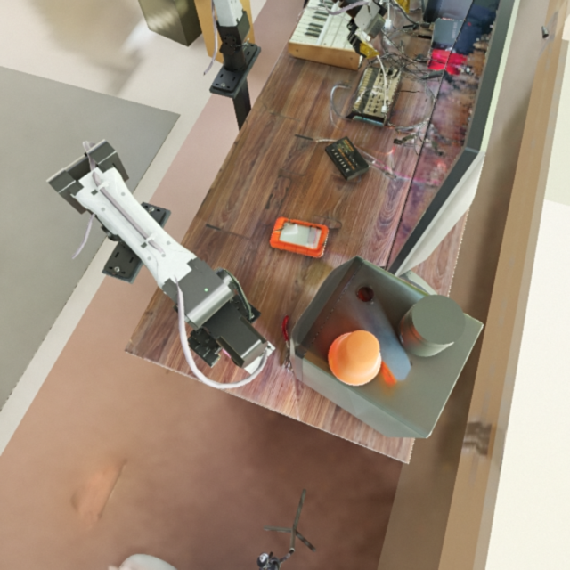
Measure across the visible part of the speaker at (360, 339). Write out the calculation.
Real span: about 23.7 cm
Opposite edges: (305, 309), (452, 389)
Apparent span = sqrt((452 - 305)^2 + (389 - 309)^2) = 167 px
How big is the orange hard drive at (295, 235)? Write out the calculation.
Real span: about 12.9 cm
Opposite edges: (273, 231), (325, 242)
Apparent span = sqrt((325 - 273)^2 + (242 - 231)^2) = 53 px
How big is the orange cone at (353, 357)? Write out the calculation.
Real span: about 7.1 cm
Opposite edges: (328, 357), (380, 357)
Apparent span = 380 - 328 = 52 px
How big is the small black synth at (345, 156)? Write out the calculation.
Real span: about 11.7 cm
Opposite edges: (334, 141), (359, 175)
Apparent span = sqrt((359 - 334)^2 + (175 - 141)^2) = 42 px
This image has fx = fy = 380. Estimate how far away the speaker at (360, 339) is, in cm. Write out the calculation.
Distance from the camera = focal length * real span / apparent span = 380 * 23.7 / 167 = 53.9 cm
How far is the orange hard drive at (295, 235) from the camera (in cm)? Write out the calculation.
Distance from the camera = focal length * real span / apparent span = 380 * 12.9 / 53 = 92.5 cm
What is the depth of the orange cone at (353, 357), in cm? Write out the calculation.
Distance from the camera = focal length * real span / apparent span = 380 * 7.1 / 52 = 51.9 cm
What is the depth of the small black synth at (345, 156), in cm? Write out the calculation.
Distance from the camera = focal length * real span / apparent span = 380 * 11.7 / 42 = 105.9 cm
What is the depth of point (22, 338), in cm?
167.0
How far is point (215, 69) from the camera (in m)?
2.241
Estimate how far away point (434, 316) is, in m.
0.486
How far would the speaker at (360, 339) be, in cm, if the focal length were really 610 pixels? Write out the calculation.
Distance from the camera = focal length * real span / apparent span = 610 * 23.7 / 167 = 86.6 cm
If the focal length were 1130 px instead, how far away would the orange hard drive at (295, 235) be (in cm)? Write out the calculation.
Distance from the camera = focal length * real span / apparent span = 1130 * 12.9 / 53 = 275.0 cm
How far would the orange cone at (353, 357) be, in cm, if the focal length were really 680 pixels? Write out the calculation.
Distance from the camera = focal length * real span / apparent span = 680 * 7.1 / 52 = 92.8 cm
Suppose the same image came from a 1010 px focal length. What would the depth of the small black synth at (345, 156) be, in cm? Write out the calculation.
Distance from the camera = focal length * real span / apparent span = 1010 * 11.7 / 42 = 281.4 cm
